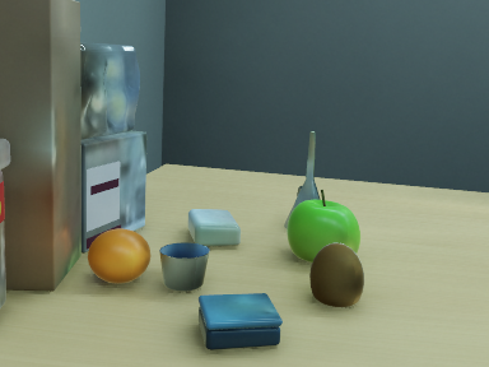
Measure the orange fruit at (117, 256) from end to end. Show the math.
True span ≈ 5.6 cm
Endpoints: (98, 277), (140, 234)
Span in the image = √((140 - 98)² + (277 - 234)²) = 60 px
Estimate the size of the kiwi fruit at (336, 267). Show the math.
True span ≈ 5.9 cm
Endpoints: (336, 243), (336, 307)
Span in the image = 307 - 243 = 64 px
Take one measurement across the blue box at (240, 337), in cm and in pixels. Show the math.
True span ≈ 6.0 cm
Endpoints: (200, 327), (272, 345)
Span in the image = √((272 - 200)² + (345 - 327)²) = 74 px
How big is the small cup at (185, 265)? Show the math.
True span ≈ 4.4 cm
Endpoints: (161, 269), (207, 263)
Span in the image = √((207 - 161)² + (269 - 263)²) = 46 px
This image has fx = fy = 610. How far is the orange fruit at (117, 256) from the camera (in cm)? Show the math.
Depth = focal length · true span / span in the image = 610 · 5.6 / 60 = 56.9 cm
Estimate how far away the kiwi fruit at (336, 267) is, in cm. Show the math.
Depth = focal length · true span / span in the image = 610 · 5.9 / 64 = 56.2 cm
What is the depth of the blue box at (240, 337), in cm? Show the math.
Depth = focal length · true span / span in the image = 610 · 6.0 / 74 = 49.5 cm
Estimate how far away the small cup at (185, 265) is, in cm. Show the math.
Depth = focal length · true span / span in the image = 610 · 4.4 / 46 = 58.3 cm
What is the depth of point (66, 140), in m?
0.58
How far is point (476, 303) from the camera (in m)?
0.61
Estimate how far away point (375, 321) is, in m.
0.55
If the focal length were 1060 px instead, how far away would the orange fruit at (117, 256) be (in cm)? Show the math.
Depth = focal length · true span / span in the image = 1060 · 5.6 / 60 = 98.9 cm
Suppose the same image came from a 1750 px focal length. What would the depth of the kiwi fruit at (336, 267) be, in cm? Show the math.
Depth = focal length · true span / span in the image = 1750 · 5.9 / 64 = 161.3 cm
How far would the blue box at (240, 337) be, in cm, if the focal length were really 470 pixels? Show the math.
Depth = focal length · true span / span in the image = 470 · 6.0 / 74 = 38.1 cm
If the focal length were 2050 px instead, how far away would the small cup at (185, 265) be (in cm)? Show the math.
Depth = focal length · true span / span in the image = 2050 · 4.4 / 46 = 196.1 cm
